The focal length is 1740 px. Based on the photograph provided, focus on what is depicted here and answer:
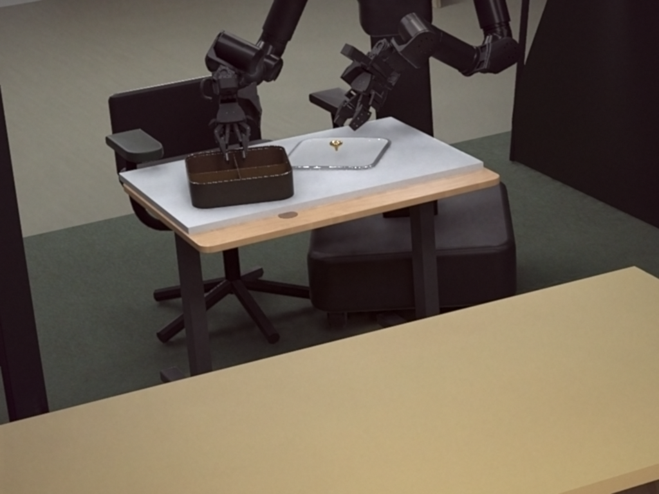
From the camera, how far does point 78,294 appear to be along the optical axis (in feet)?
17.579

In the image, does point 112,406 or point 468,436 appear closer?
point 468,436

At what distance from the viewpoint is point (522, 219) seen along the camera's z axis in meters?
5.688

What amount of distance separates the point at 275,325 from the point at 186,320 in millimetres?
650

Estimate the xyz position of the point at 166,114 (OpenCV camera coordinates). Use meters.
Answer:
(-0.478, -0.390, 5.100)

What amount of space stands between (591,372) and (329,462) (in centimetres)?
48.9

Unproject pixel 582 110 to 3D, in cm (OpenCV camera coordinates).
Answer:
(84.0, -45.3, 576.9)

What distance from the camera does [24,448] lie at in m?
2.677

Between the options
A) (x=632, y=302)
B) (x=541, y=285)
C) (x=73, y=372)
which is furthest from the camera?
(x=541, y=285)

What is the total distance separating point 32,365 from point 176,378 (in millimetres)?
1575

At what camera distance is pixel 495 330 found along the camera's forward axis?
2966 millimetres

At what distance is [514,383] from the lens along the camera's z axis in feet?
9.068

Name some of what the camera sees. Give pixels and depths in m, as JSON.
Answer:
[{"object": "divided box", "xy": [205, 174], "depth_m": 4.291}, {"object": "clear square lid", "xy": [330, 155], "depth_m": 4.488}]

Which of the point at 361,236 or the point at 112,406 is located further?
the point at 361,236

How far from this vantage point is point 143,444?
2657 millimetres

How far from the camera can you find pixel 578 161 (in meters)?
5.846

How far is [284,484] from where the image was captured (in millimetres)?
2503

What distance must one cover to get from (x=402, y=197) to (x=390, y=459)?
5.662 ft
